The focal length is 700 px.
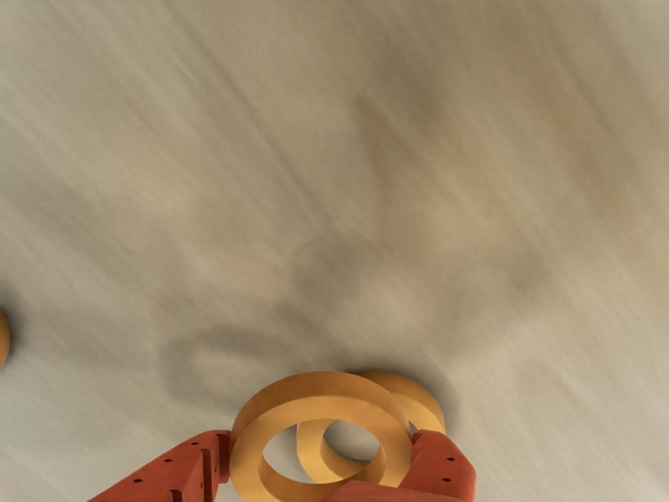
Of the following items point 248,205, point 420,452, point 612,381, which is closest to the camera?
point 420,452

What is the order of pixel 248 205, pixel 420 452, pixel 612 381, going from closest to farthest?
pixel 420 452
pixel 248 205
pixel 612 381

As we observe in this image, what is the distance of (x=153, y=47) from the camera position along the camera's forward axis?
0.15m

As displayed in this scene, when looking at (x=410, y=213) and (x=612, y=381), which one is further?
(x=612, y=381)

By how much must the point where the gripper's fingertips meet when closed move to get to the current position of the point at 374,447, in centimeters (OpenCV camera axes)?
(2.0, 1.4, 4.1)

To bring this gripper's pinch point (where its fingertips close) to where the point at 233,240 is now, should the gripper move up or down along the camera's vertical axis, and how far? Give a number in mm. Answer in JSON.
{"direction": "up", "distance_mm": 47}

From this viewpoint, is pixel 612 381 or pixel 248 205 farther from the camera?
pixel 612 381

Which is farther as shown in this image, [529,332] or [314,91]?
[529,332]

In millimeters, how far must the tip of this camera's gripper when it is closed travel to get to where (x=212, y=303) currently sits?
42

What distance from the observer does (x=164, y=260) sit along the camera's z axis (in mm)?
177

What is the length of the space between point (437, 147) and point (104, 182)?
78mm

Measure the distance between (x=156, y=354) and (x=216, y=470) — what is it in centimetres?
4.9

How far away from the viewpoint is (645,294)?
0.590 feet

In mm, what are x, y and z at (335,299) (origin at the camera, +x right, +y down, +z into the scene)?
(0, 12, 182)

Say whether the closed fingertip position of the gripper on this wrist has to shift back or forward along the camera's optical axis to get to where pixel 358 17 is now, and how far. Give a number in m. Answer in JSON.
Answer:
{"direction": "back", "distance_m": 0.020}

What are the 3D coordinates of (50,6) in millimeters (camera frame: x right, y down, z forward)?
(-59, -51, 147)

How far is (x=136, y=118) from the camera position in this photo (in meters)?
0.16

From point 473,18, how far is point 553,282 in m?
0.07

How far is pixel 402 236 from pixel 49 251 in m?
0.09

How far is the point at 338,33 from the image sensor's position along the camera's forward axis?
0.487 feet

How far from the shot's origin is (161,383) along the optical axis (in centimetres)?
19.7

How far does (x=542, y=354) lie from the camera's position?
190mm

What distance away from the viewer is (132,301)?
0.18 metres

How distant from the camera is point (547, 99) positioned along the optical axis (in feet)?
0.51

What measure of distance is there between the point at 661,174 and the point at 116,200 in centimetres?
12.8

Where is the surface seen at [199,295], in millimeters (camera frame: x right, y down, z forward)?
(-35, 11, 182)
